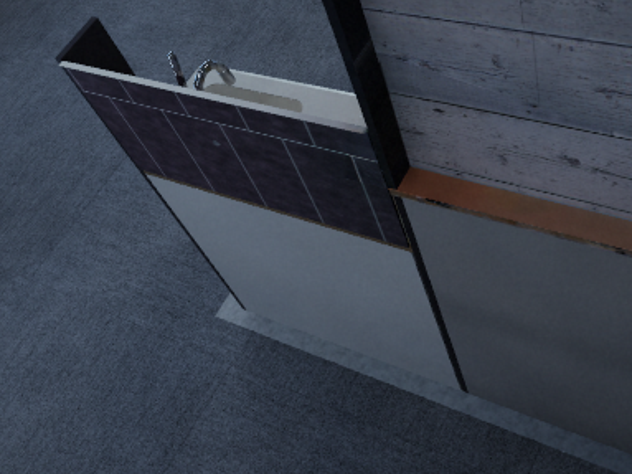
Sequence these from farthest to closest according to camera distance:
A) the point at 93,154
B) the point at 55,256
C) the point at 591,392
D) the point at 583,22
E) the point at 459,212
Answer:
the point at 93,154 > the point at 55,256 > the point at 591,392 > the point at 459,212 > the point at 583,22

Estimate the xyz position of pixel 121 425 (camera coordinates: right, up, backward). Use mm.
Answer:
(-375, -364, -1500)

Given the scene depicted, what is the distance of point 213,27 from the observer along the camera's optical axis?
217.2 centimetres

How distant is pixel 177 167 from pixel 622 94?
0.685 m

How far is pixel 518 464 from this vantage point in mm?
1218

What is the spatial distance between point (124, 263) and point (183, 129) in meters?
0.780

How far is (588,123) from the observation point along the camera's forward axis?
694mm

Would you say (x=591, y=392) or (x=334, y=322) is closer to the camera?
(x=591, y=392)

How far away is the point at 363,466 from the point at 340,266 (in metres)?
0.380

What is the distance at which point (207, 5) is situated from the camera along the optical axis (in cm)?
224.1

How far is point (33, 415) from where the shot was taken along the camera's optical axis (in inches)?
62.14

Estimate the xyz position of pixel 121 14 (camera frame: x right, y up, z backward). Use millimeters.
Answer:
(-569, 651, -2348)

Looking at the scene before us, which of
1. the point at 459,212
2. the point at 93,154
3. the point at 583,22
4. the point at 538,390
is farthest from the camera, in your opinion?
the point at 93,154

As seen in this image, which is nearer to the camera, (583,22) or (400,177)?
(583,22)

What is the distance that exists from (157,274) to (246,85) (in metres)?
0.727

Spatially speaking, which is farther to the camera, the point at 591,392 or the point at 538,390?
the point at 538,390

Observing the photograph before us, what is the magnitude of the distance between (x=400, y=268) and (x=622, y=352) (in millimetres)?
307

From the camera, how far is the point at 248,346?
59.73 inches

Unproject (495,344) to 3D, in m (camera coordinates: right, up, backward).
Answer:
(0.259, -0.155, -1.094)

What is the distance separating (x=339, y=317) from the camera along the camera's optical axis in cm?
133.3

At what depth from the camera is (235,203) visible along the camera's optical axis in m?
1.159

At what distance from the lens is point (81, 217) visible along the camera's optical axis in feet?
6.175

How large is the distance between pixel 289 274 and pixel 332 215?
28.6 centimetres
